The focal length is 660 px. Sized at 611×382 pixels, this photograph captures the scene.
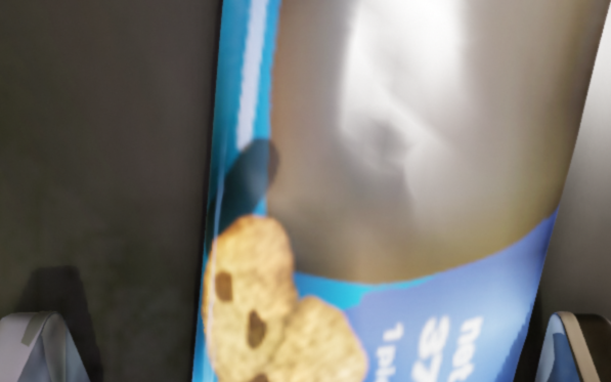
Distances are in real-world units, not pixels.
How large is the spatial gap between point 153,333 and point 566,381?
60mm

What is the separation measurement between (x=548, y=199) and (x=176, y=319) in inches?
2.23

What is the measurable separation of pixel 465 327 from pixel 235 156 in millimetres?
34

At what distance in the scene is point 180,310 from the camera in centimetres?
10.1

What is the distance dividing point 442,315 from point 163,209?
1.68 inches

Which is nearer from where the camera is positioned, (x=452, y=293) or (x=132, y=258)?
(x=452, y=293)

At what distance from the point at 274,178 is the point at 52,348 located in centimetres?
3.4

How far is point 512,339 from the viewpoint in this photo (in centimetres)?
8.3

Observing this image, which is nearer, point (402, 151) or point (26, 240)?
point (402, 151)

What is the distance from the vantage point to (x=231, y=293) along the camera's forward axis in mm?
80

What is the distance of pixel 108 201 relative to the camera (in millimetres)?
97

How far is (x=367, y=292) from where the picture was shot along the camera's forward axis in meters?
0.078

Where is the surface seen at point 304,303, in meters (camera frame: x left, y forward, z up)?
(0.000, 0.079, -0.013)

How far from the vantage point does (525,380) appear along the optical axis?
0.325 ft

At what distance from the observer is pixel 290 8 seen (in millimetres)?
71

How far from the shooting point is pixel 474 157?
2.91 inches

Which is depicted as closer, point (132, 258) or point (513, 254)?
point (513, 254)

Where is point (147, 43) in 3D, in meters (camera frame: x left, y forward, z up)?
(0.021, 0.092, 0.020)

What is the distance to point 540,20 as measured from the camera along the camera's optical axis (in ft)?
0.233

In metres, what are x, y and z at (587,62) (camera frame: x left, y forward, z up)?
(-0.032, 0.074, 0.015)

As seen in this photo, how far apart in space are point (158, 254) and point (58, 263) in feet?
0.048
